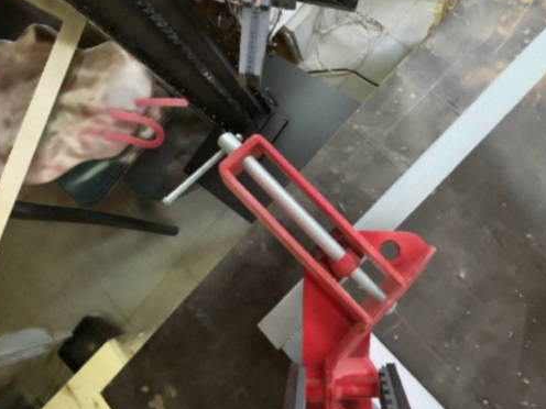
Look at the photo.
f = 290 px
additional distance the spot at x=30, y=110 beyond the spot at x=541, y=164	55.5cm
Distance (the spot at x=532, y=198, the spot at x=338, y=242)	23.6cm
the spot at x=135, y=302 camera depth	139.3cm
range to the spot at x=338, y=242	12.8cm
